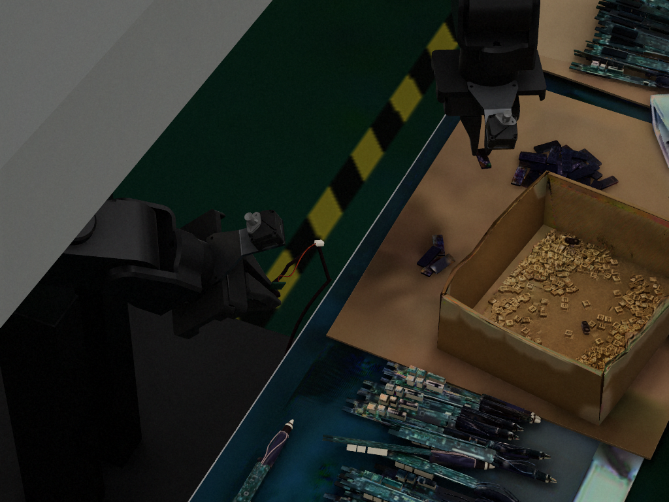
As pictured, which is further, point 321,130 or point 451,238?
point 321,130

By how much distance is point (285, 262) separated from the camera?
271.1cm

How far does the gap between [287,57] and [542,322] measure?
151.9cm

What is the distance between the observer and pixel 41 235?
0.707 meters

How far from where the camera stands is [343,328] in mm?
1625

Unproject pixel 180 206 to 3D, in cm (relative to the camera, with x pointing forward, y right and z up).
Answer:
(279.6, -24.7, 7.1)

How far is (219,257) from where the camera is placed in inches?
59.40

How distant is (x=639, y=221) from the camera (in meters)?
1.651

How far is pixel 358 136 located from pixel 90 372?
102.2cm

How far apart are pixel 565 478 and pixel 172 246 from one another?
39.5cm

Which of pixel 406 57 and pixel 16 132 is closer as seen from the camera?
pixel 16 132

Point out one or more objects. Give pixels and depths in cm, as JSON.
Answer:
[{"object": "cardboard box", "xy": [526, 313], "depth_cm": 163.7}, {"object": "circuit board", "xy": [464, 463], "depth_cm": 150.8}]

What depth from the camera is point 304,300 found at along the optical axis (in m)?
2.654

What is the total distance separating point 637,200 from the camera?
69.03 inches

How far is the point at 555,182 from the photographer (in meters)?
1.677

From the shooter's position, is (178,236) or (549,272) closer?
(178,236)

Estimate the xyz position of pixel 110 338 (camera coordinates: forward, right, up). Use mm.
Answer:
(1960, -253, -98)

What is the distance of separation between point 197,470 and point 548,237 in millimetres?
629
